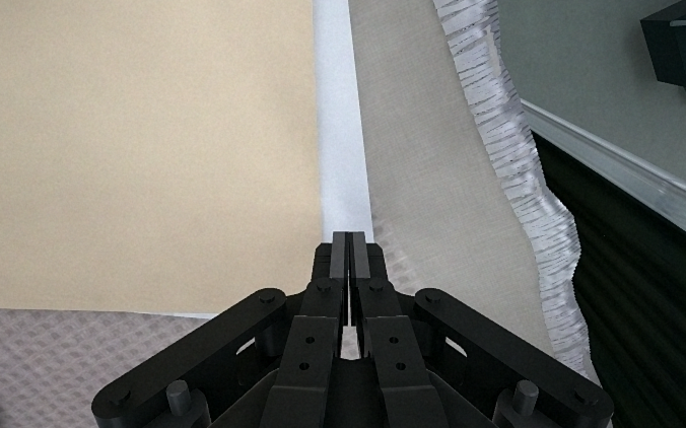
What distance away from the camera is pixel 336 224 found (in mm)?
202

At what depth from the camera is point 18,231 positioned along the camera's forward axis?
0.20m

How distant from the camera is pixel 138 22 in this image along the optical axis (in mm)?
162

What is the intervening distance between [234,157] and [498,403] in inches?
5.54

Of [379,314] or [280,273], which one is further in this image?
[280,273]

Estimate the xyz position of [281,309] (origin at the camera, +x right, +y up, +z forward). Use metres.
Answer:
(-0.019, -0.030, 0.129)

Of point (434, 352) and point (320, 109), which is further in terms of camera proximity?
point (320, 109)

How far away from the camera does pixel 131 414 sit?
9.5cm

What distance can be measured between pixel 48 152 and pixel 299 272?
0.13 m

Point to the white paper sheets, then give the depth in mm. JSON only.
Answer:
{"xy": [337, 212], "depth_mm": 199}

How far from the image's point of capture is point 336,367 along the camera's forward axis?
4.22 inches

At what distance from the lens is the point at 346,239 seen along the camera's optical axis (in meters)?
0.17

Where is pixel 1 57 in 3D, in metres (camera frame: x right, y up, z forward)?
(-0.139, 0.064, 0.169)

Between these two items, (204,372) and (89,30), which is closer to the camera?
(204,372)

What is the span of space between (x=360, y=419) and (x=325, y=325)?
0.03 meters

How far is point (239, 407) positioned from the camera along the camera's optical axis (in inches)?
3.80

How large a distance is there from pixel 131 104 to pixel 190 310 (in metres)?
0.11

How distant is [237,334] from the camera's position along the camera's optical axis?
117 millimetres
